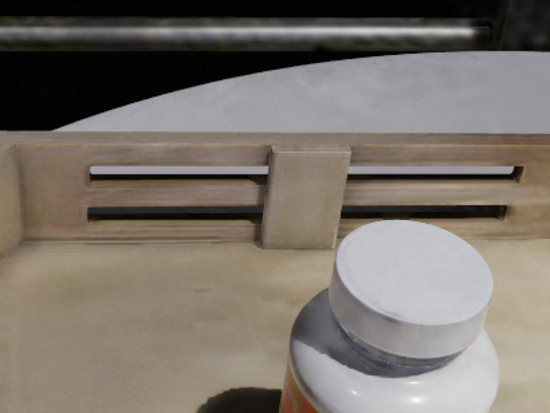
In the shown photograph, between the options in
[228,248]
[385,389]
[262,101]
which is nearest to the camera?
[385,389]

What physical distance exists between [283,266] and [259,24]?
1.754 feet

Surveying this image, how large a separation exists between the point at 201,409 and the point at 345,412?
9.9 centimetres

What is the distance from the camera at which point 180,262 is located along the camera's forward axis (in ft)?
1.274

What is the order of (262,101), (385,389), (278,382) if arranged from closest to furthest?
(385,389) < (278,382) < (262,101)

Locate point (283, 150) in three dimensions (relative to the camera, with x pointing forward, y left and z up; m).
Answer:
(0.371, -0.003, 0.021)

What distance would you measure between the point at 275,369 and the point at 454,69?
10.22 inches

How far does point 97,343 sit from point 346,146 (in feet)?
0.396

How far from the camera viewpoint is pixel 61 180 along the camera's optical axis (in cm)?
37.0

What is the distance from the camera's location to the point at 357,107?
19.76 inches

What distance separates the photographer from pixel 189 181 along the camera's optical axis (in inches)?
15.05

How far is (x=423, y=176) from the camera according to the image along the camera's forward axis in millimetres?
402

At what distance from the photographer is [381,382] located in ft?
0.797

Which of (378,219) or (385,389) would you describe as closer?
(385,389)

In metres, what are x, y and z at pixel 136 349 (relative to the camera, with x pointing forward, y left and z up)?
(0.348, 0.050, -0.051)

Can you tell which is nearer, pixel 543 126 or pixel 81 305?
pixel 81 305

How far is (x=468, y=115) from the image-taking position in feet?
1.661

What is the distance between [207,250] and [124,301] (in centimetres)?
4.5

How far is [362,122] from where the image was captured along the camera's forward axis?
0.491 m

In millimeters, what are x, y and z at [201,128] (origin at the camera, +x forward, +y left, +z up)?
(472, 36, 38)

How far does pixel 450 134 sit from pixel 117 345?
0.155m

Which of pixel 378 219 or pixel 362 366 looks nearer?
pixel 362 366

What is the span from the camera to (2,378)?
331 mm
